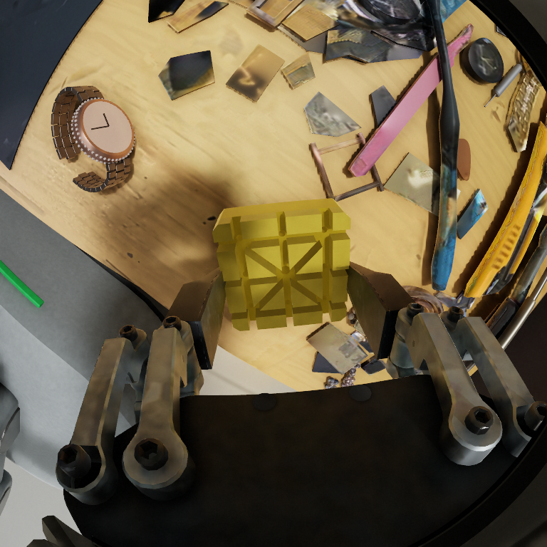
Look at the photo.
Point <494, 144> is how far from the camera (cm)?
approximately 13 cm

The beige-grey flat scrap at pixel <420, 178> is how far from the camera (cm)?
approximately 14 cm

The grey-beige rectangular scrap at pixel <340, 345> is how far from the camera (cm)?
approximately 19 cm

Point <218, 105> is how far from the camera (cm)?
approximately 13 cm

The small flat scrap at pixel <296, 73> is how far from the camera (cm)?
approximately 12 cm

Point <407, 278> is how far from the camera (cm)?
approximately 17 cm

